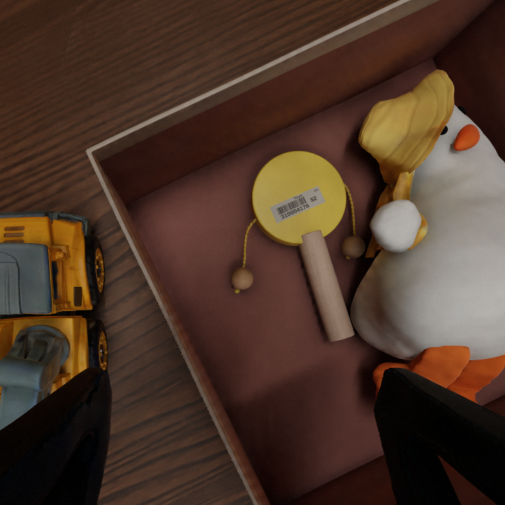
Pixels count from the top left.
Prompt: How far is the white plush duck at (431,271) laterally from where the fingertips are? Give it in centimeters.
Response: The left/right gap between the gripper fingers and the white plush duck at (431,271) measures 8.1 centimeters right.

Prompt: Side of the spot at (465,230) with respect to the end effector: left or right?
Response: Horizontally, the spot at (465,230) is offset from the gripper to the right.

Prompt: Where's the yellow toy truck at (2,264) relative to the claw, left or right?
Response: From the hand's current position, the yellow toy truck at (2,264) is to the left.

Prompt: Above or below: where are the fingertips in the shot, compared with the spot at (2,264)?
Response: In the shot, the fingertips are below the spot at (2,264).

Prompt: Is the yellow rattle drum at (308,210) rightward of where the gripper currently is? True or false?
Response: True

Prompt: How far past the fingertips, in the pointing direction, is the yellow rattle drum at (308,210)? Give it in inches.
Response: In the pointing direction, the distance still to close between the jaws and the yellow rattle drum at (308,210) is 5.9 inches.

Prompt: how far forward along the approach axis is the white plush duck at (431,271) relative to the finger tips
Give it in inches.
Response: The axial distance from the jaws to the white plush duck at (431,271) is 3.2 inches.

